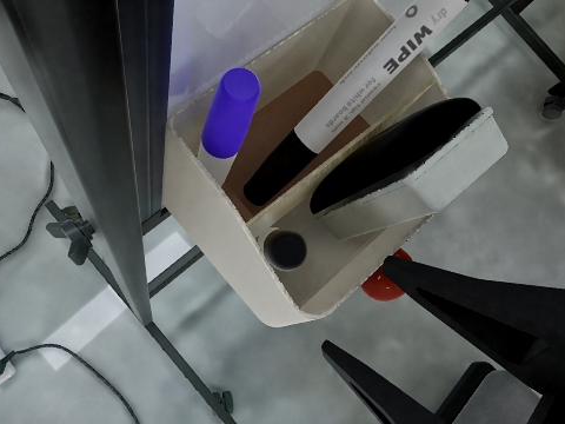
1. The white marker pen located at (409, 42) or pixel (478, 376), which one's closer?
Looking at pixel (478, 376) and the white marker pen located at (409, 42), what sits nearer the lens is the white marker pen located at (409, 42).
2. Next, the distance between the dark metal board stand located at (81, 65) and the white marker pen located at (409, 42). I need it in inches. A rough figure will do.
The segment joining the dark metal board stand located at (81, 65) and the white marker pen located at (409, 42) has a length of 6 inches.
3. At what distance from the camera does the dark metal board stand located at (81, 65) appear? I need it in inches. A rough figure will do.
As far as I can tell, the dark metal board stand located at (81, 65) is 4 inches from the camera.
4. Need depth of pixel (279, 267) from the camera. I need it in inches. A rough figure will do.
From the lens, pixel (279, 267) is about 8 inches away.
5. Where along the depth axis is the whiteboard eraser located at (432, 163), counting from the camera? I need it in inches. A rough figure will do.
The whiteboard eraser located at (432, 163) appears at a camera distance of 8 inches.
